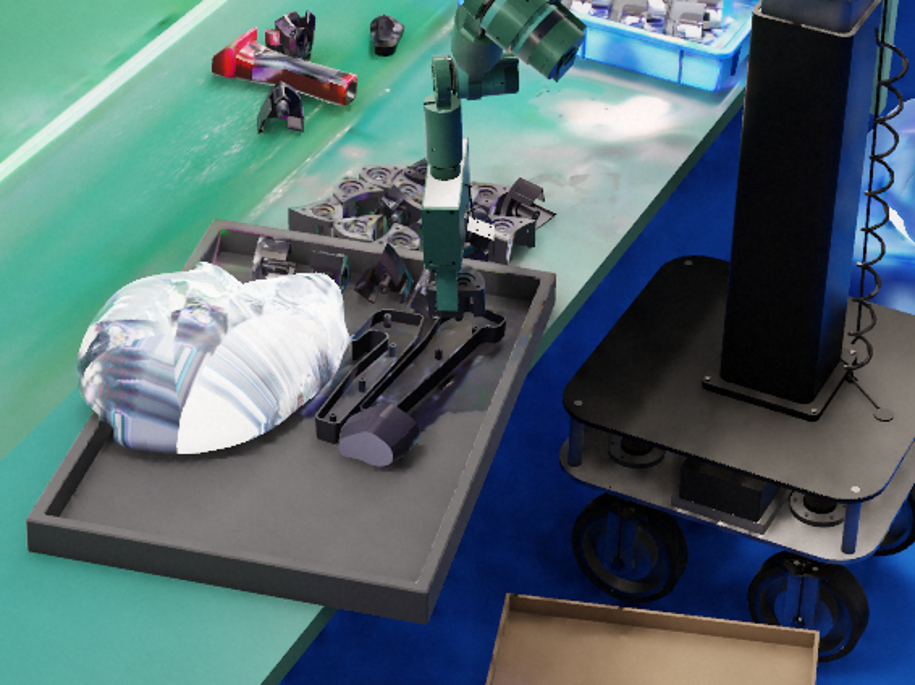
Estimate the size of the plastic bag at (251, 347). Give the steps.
Physical span ≈ 33.2 cm
Edges: (77, 378), (347, 331)
Apparent span = √((347 - 77)² + (378 - 331)²) = 274 px
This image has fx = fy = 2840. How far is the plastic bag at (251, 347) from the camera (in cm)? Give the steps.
Depth = focal length · physical span / apparent span = 2840 · 33.2 / 274 = 344.1 cm
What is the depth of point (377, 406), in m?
3.289
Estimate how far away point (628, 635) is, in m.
3.602
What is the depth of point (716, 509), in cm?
390.3
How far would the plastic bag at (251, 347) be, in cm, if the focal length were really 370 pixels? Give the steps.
Depth = focal length · physical span / apparent span = 370 · 33.2 / 274 = 44.8 cm
